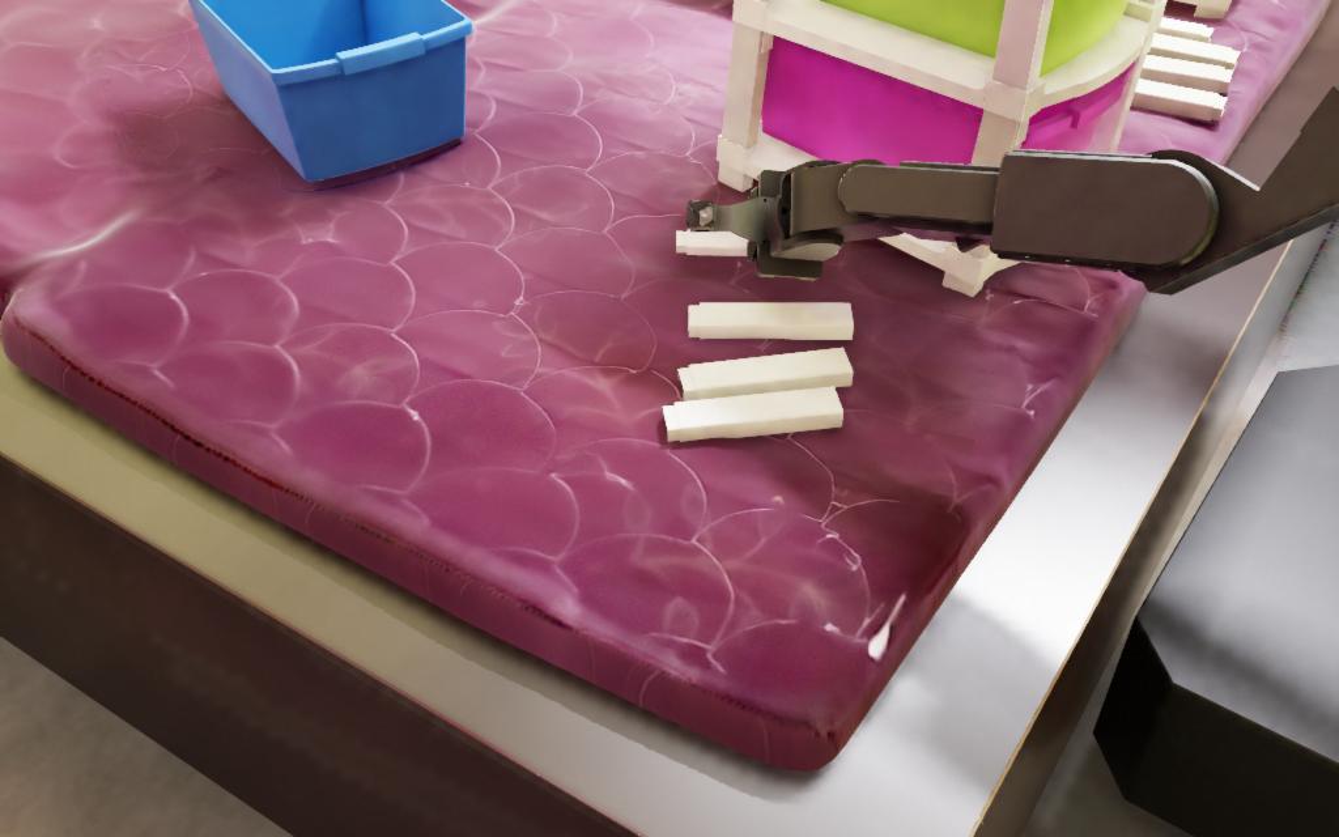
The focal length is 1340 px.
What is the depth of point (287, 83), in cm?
139.3
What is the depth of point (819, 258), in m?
1.26
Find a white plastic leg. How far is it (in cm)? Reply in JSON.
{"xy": [764, 326], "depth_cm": 130.6}
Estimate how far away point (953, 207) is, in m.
1.10
